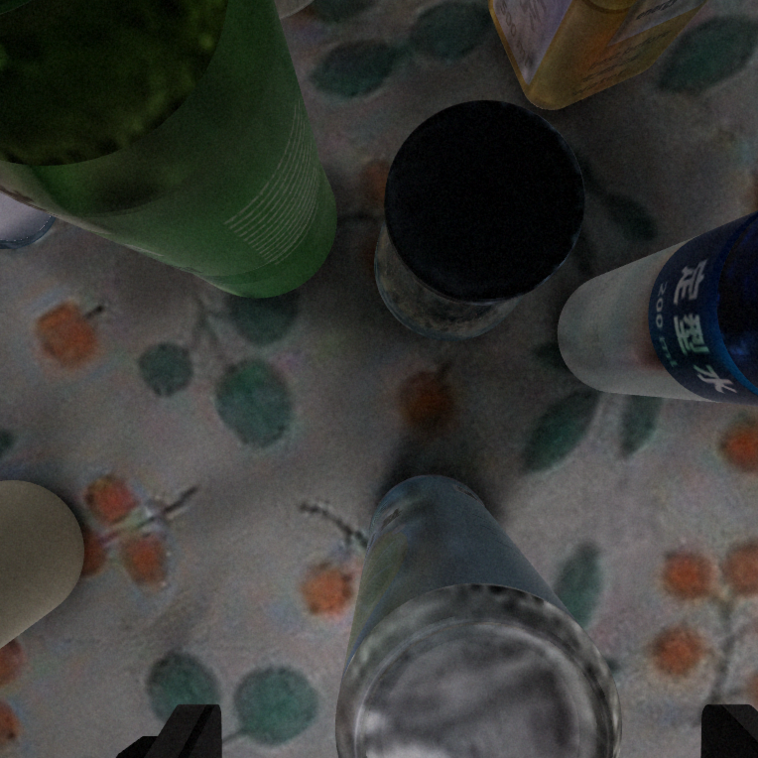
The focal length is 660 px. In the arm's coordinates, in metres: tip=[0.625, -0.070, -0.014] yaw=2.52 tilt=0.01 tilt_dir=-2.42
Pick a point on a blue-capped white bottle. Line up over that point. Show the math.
Blue-capped white bottle: at (667, 303)
Spot straight below the gripper: (455, 725)
Error right in the picture ~ 0.055 m
Error up in the picture ~ 0.085 m
Picture right, in the arm's axes = (cos(yaw), sin(yaw)) = (cos(2.52), sin(2.52)) = (-0.813, 0.582)
Picture up, in the arm's axes = (-sin(yaw), cos(yaw)) = (-0.582, -0.813)
Move = error right * picture right + error up * picture up = 0.055 * (-0.813, 0.582) + 0.085 * (-0.582, -0.813) = (-0.094, -0.037) m
New position = tip + move = (0.625, -0.070) + (-0.094, -0.037) = (0.531, -0.107) m
Length of the move = sqrt((-0.094)**2 + (-0.037)**2) = 0.101 m
Lined up already (within 0.02 m)? 0.101 >= 0.02, so no
